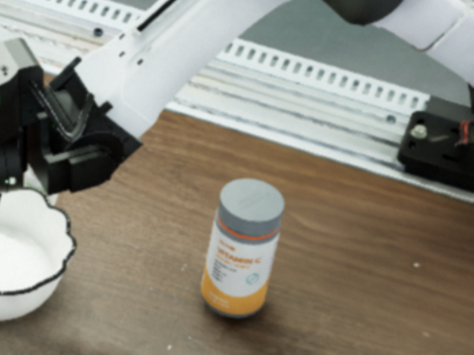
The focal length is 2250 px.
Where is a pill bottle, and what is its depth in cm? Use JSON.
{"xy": [238, 260], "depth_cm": 179.4}
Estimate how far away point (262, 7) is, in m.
1.715
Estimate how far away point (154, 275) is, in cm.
186.7
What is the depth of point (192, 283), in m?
1.863
